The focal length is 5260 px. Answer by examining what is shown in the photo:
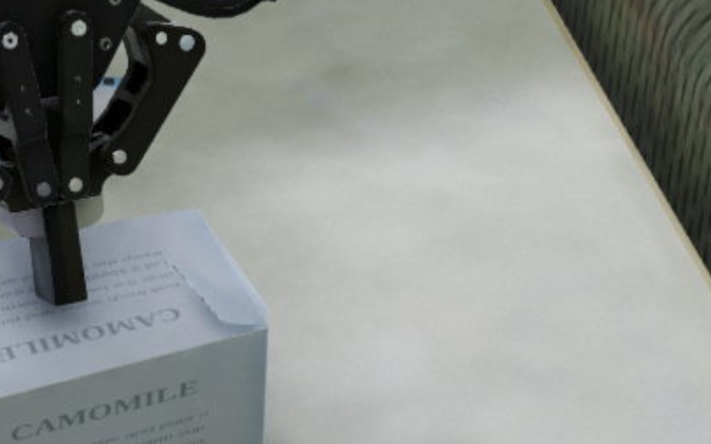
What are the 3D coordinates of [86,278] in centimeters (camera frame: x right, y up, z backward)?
(-9.8, -2.1, -192.5)

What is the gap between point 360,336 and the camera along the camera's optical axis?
80.93 inches

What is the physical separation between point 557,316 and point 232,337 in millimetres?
204

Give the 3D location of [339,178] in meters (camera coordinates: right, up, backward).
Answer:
(-0.006, 0.018, -2.140)

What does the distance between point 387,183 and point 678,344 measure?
15.1 cm

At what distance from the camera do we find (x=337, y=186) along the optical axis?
213.5 centimetres

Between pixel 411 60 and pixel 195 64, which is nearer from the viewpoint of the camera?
pixel 195 64

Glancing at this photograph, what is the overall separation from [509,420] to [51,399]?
8.37 inches

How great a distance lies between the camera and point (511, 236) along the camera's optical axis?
6.939ft

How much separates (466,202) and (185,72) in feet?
0.868

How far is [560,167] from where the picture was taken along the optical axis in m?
2.155

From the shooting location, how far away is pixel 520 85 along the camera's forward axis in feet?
7.223

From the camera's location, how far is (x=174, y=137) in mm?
2156

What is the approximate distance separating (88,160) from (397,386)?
0.204m

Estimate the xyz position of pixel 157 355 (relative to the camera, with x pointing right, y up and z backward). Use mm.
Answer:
(-72, -48, -1900)

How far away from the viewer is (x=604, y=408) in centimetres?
202.8

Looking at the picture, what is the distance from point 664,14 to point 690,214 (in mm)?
89

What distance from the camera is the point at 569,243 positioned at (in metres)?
2.114

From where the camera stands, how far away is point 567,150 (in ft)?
7.106
